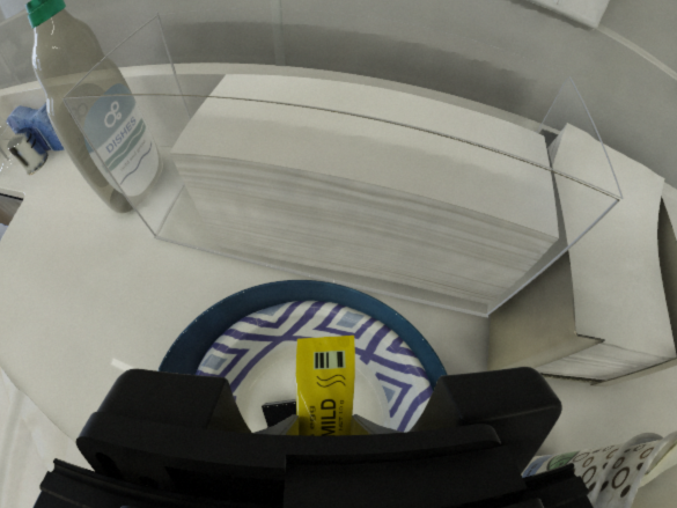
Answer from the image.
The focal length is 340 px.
Which one is closer to the lens, the spot at column 162, row 8 or the spot at column 631, row 306, in this image?
1: the spot at column 162, row 8
2: the spot at column 631, row 306
Answer:
2
Check: the clear container at column 190, row 191 nearer than 30 cm to camera?
1: No
2: Yes
Answer:
2
Tell me which of the spot at column 580, row 321 and the spot at column 588, row 372 is more distant from the lens.
1: the spot at column 580, row 321
2: the spot at column 588, row 372
Answer:
2
Seen from the camera, which is farther off, the spot at column 641, row 458 or the blue bowl at column 254, row 301?
1: the blue bowl at column 254, row 301
2: the spot at column 641, row 458
Answer:
1
How far is the spot at column 446, row 115 from me, looking through this camera?
1: 85.1 cm
2: 52.3 cm
3: 32.2 cm
4: 19.8 cm
Answer:
4
distance from camera to the spot at column 86, row 464?
1: 25.1 cm
2: 17.8 cm
Answer:
2
how far away is the spot at column 580, row 321 from the spot at column 588, row 372
1: 42.1 cm
2: 19.3 cm
3: 8.8 cm
4: 92.0 cm
Answer:
3
Between the blue bowl at column 254, row 301 and the clear container at column 190, row 191, how far is it?
1: 17.5 cm
2: 3.9 cm
3: 8.3 cm
Answer:
3
